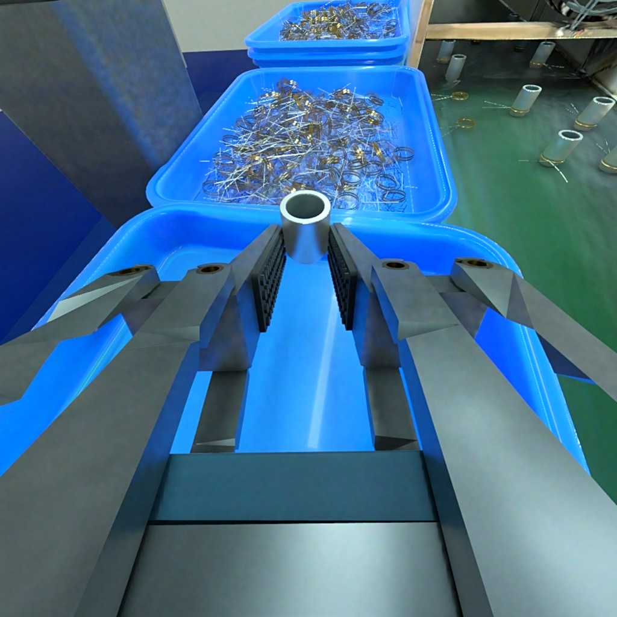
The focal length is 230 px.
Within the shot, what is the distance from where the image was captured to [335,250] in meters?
0.090

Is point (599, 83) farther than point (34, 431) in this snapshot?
Yes

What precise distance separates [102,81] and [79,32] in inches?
1.01

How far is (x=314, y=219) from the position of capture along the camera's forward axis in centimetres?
10.6

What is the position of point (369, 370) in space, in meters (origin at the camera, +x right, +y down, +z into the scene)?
(0.016, 0.016, 0.061)

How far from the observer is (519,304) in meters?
0.038

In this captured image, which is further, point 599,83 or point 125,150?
point 599,83

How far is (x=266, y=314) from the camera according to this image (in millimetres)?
75

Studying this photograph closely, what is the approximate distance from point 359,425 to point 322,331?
0.065 m

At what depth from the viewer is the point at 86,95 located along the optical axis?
0.647ft

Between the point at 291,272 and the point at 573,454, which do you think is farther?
the point at 291,272

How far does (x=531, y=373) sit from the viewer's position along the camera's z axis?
117 millimetres

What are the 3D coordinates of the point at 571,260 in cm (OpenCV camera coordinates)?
(25.4, -4.6, 22.1)

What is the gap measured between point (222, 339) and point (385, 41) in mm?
572

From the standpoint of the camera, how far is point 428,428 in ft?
0.065

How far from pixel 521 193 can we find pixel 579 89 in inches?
14.32

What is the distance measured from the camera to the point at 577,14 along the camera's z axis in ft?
1.054
